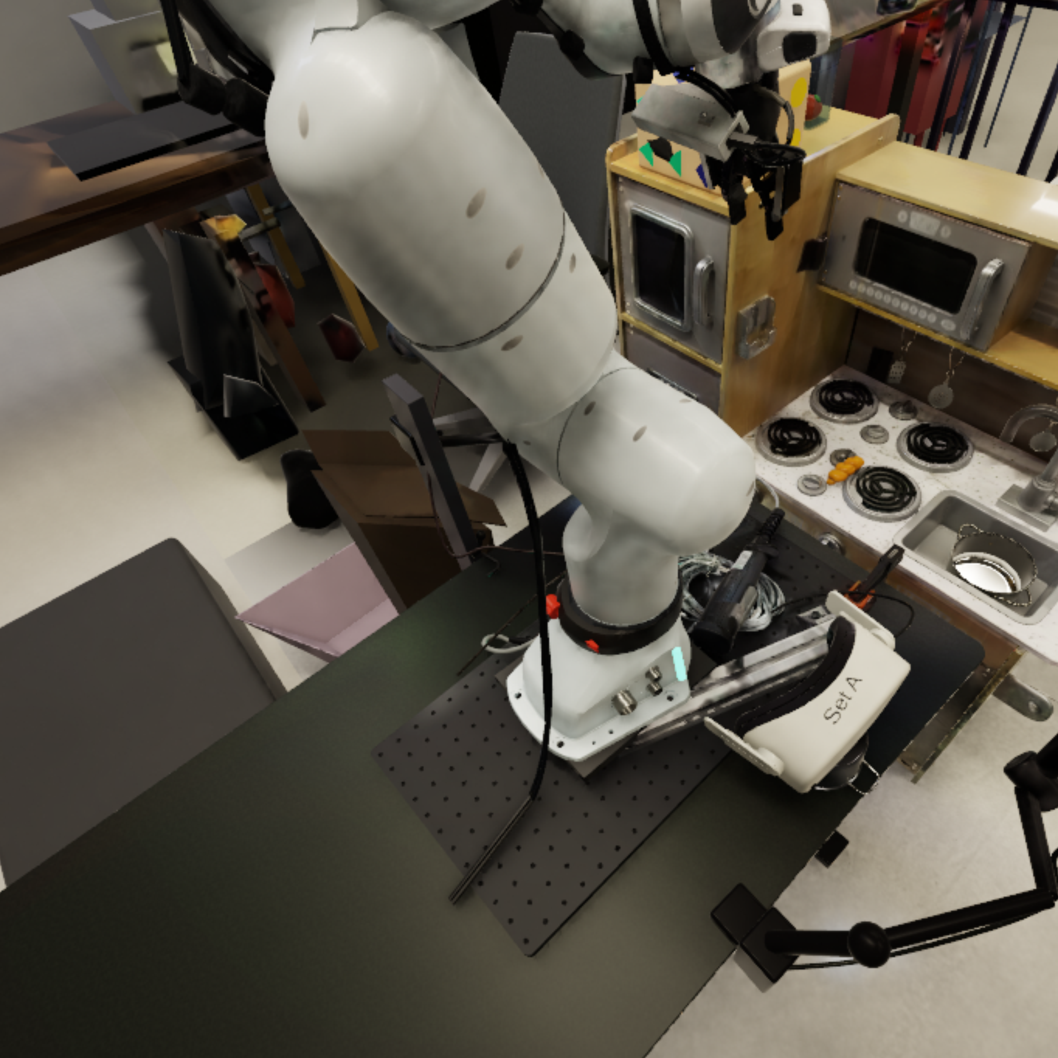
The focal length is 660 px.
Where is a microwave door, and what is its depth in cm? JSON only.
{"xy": [981, 273], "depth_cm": 91.9}
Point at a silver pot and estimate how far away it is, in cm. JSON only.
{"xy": [968, 562], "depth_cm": 115.9}
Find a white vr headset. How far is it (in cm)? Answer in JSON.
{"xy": [809, 709], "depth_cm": 62.6}
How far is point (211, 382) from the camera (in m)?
1.98
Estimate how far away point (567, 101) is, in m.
1.55
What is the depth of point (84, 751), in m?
1.35
